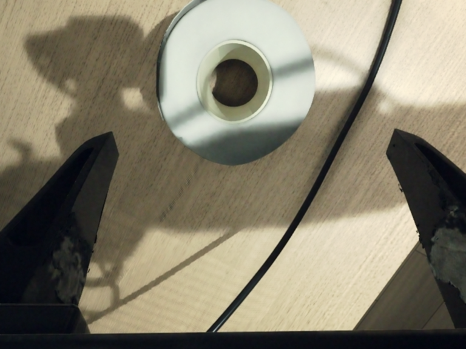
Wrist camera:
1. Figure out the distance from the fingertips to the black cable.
15.2 centimetres
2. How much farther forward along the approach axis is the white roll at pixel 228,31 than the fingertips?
6.5 centimetres
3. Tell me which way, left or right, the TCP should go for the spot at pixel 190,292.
Left
